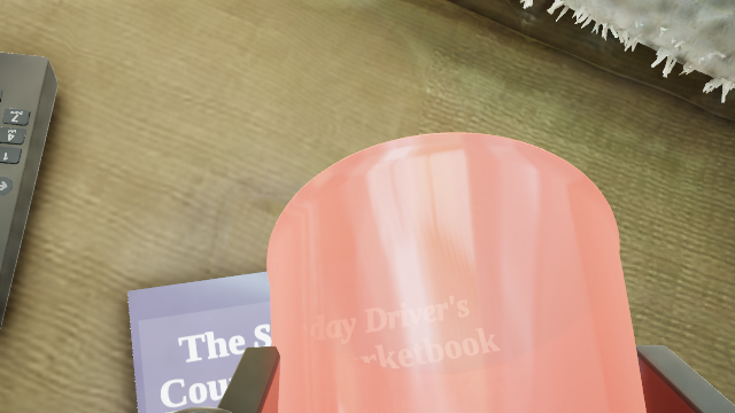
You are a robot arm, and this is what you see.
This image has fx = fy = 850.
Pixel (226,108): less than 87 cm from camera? yes
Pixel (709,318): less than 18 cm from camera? no
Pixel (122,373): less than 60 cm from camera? yes
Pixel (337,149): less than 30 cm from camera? no
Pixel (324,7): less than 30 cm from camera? no
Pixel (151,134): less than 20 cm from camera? no
